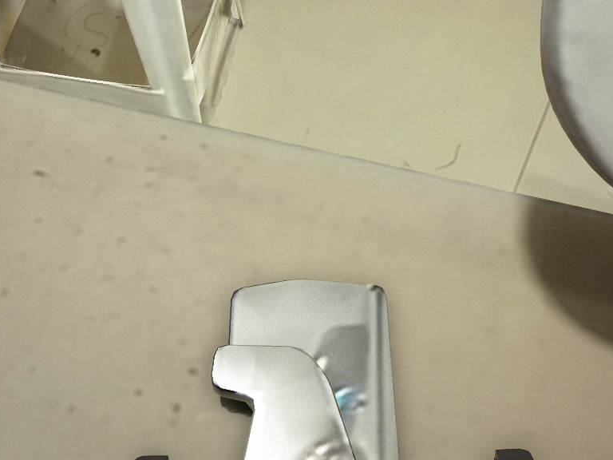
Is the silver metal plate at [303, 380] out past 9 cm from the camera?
Yes.
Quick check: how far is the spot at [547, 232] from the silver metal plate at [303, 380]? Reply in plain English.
I'd say 8.4 cm.
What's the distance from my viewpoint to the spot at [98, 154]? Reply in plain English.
It's about 23.7 cm away.
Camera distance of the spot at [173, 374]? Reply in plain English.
Approximately 20.5 cm.
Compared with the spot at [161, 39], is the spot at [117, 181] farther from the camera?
No.
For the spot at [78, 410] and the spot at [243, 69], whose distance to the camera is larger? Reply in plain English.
The farther one is the spot at [243, 69].
